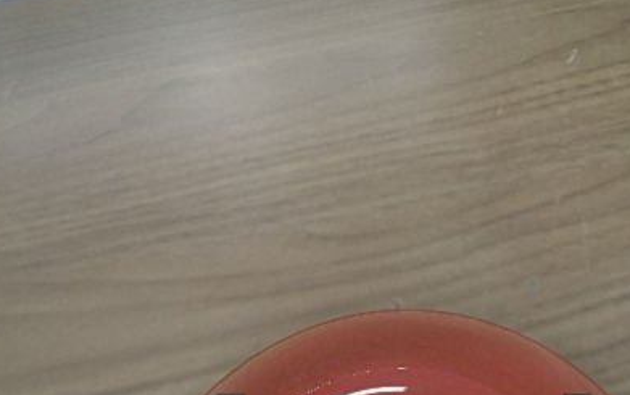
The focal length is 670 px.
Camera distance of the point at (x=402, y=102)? Depth: 26 centimetres.
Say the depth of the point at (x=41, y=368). About 22 centimetres.
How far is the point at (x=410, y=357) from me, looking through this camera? Somewhere near 15 centimetres.
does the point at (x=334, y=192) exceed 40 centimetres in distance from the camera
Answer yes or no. No
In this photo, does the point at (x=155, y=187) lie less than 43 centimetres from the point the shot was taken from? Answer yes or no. Yes
